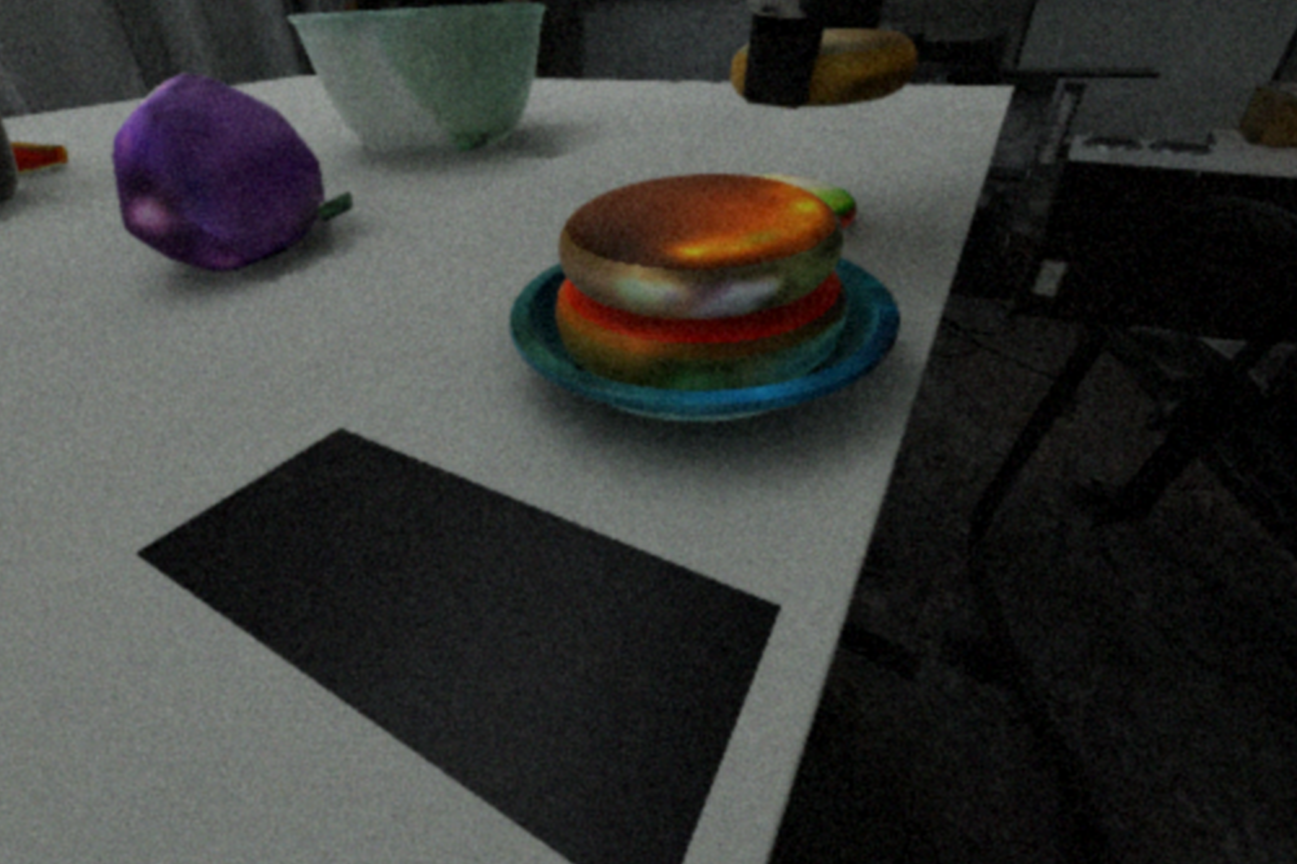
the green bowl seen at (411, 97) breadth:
0.09 m
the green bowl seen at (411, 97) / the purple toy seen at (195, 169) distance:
0.18 m
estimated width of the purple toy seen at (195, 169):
0.07 m
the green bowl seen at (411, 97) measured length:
0.13 m
